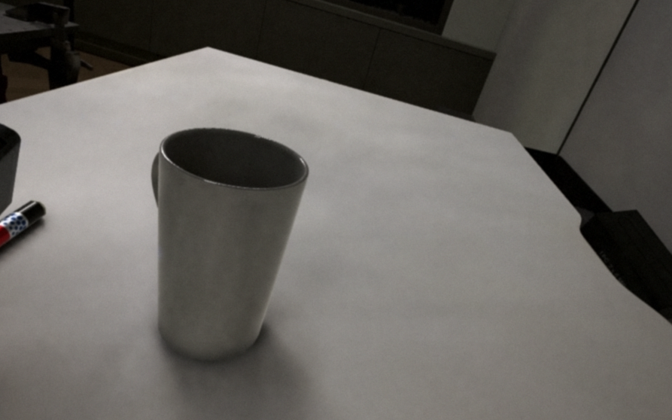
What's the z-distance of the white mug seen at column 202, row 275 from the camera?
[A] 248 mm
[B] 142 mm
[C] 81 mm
[A]

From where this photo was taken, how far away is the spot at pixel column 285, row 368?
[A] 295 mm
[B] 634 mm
[A]

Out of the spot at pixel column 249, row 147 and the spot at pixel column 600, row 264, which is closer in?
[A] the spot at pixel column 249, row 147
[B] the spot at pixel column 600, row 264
[A]

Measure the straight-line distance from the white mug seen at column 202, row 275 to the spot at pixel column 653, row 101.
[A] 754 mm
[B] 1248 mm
[B]

